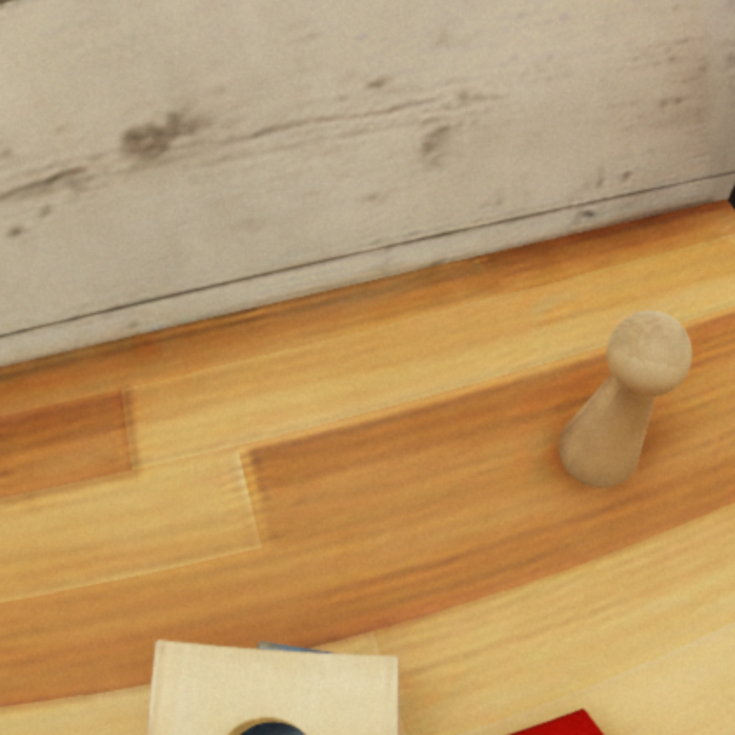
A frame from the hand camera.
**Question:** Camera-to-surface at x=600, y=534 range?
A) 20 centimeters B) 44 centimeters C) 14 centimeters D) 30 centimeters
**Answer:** A) 20 centimeters

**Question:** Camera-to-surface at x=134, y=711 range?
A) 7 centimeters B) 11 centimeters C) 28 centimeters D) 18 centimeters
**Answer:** D) 18 centimeters

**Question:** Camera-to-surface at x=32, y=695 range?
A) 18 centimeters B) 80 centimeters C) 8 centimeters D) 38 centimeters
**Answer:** A) 18 centimeters

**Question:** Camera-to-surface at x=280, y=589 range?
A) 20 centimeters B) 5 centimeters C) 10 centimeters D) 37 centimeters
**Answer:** A) 20 centimeters

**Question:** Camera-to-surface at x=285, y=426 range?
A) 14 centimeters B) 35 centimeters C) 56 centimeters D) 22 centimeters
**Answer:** D) 22 centimeters

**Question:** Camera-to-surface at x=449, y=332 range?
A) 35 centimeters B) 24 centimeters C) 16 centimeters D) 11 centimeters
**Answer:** B) 24 centimeters

